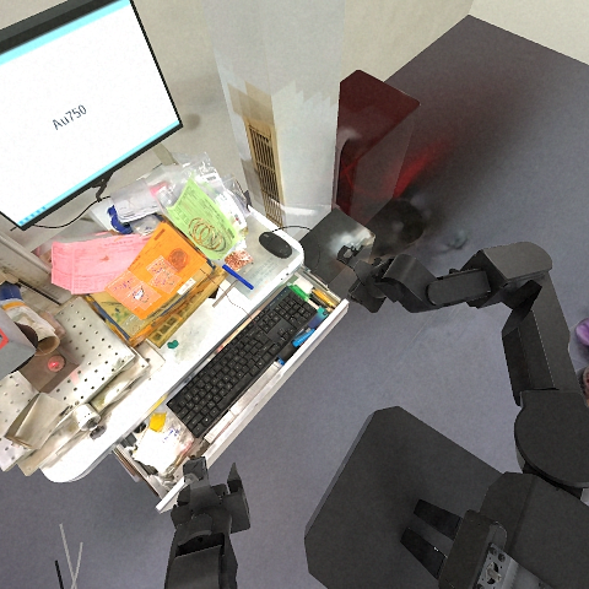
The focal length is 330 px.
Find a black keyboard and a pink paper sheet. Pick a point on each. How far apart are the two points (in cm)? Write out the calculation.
Black keyboard: pixel (203, 387), depth ≈ 84.0 cm
Pink paper sheet: pixel (114, 258), depth ≈ 86.8 cm
Difference across the image ≈ 40.6 cm
Depth difference = 86.8 − 84.0 = 2.8 cm
Total distance = √(difference across the image² + depth difference²) = √(40.6² + 2.8²) = 40.7 cm
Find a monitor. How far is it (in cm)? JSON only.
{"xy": [81, 122], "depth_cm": 67.8}
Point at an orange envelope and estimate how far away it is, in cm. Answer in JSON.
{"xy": [184, 257], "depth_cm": 87.2}
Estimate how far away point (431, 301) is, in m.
0.576
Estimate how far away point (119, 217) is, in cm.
90.2
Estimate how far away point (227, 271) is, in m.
0.912
